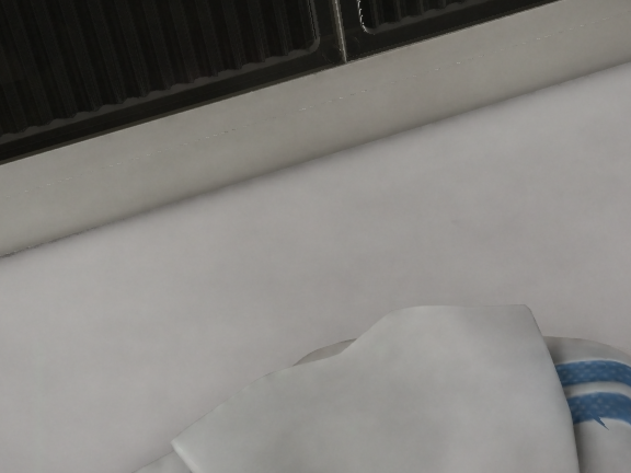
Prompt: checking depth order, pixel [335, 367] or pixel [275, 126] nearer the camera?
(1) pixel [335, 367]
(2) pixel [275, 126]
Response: 1

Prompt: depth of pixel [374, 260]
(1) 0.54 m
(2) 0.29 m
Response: 1

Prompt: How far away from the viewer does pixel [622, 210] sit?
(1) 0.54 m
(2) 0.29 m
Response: 1

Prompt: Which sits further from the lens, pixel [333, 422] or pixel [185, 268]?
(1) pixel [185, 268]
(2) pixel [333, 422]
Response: 1

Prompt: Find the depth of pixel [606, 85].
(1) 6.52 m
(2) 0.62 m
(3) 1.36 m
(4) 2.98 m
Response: 2

